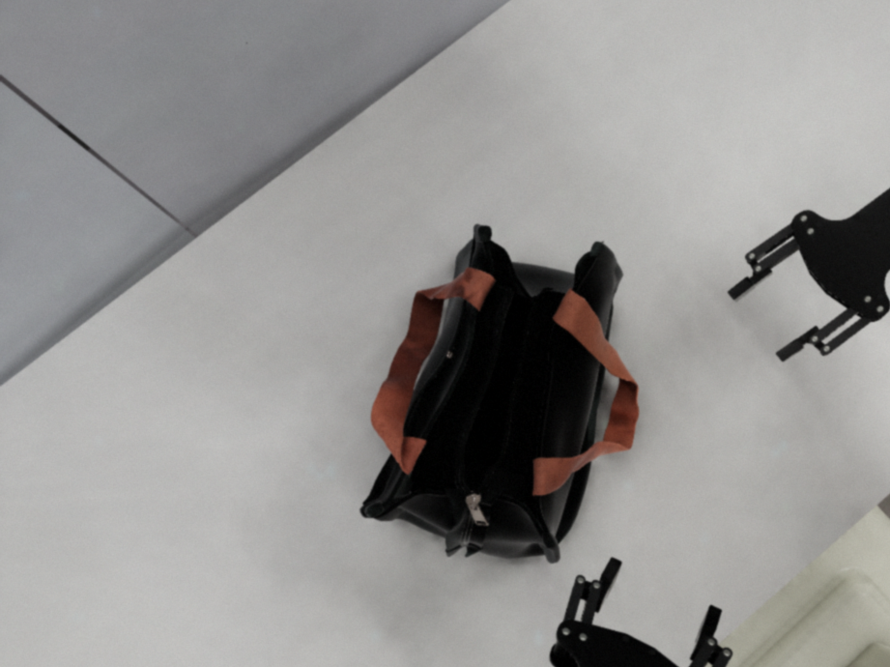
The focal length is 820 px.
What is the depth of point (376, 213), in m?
0.786
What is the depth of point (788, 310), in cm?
76.5
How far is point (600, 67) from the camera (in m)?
0.808
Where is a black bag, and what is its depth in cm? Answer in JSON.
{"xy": [525, 347], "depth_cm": 57.6}
